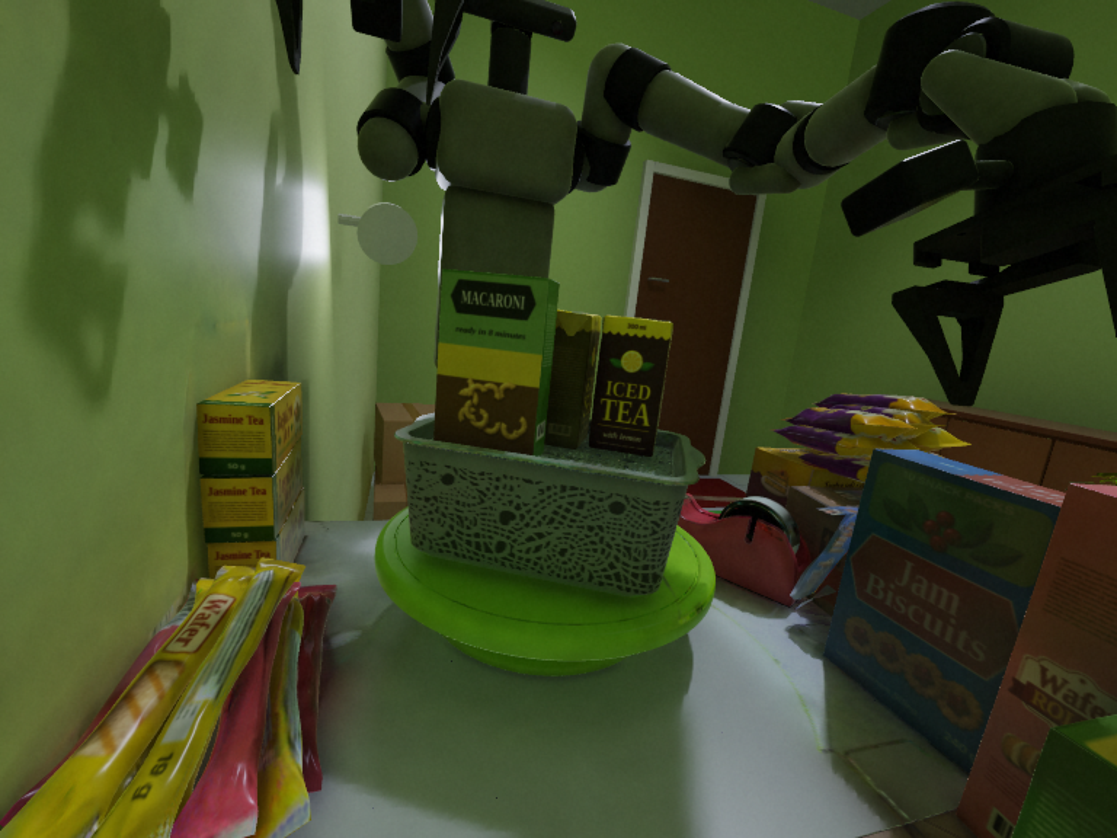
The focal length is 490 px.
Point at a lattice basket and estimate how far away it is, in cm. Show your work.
Position in the image: (482, 502)
Edges: (407, 502), (671, 543)
Span in the image = √((671 − 407)² + (543 − 502)²) = 267 px
Real span ≈ 21.2 cm
Distance = focal length × real span ÷ span in the image = 490 × 21.2 ÷ 267 = 38.9 cm
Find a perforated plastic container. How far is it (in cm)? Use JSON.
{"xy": [685, 453], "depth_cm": 43.1}
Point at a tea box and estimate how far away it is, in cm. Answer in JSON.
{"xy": [263, 507], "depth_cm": 42.2}
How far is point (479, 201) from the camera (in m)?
0.712
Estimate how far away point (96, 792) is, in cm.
21.9
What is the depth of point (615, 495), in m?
0.357
